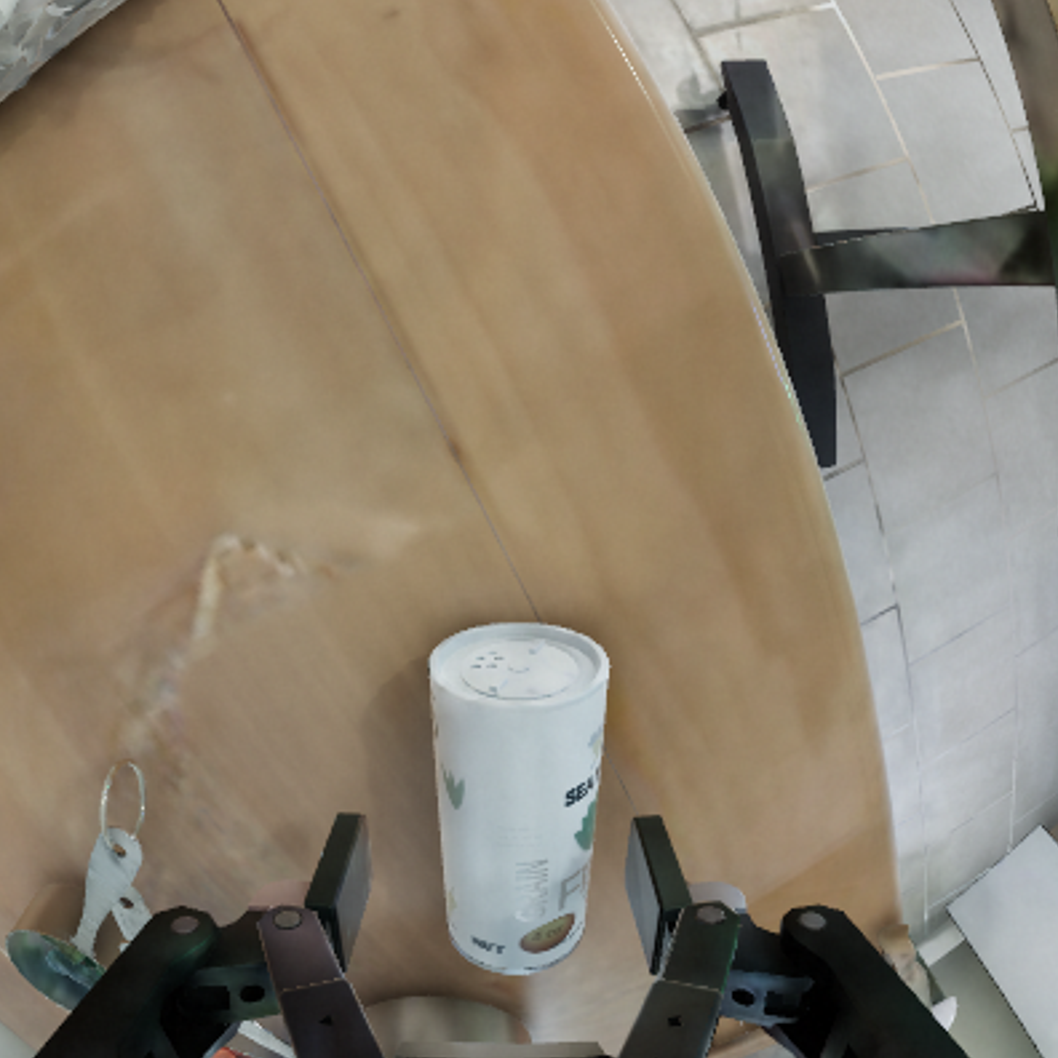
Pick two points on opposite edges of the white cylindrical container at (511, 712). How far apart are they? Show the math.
Real size ~ 3.8 cm
Edge pixels: (438, 798), (597, 798)
Size in the image = 597 - 438 = 159 px
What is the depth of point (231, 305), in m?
0.142
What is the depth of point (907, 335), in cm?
98.1
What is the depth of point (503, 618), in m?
0.170
